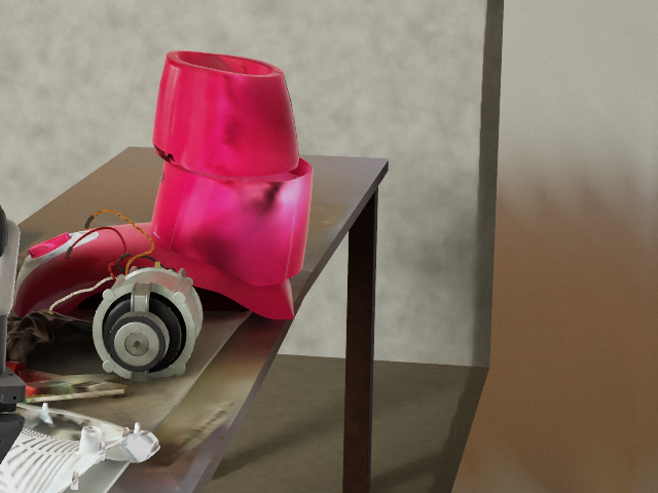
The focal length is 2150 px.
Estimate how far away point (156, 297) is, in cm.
211.5
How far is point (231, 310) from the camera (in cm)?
237.8
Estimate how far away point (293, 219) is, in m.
2.347
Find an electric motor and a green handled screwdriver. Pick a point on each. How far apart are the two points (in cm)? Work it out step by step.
Electric motor: at (131, 314), depth ~ 207.8 cm
Green handled screwdriver: at (104, 392), depth ~ 204.4 cm
Difference in the image plane ~ 7.7 cm
Depth difference = 207.8 - 204.4 = 3.4 cm
Distance = sqrt(difference in the image plane**2 + depth difference**2) = sqrt(7.7**2 + 3.4**2) = 8.4 cm
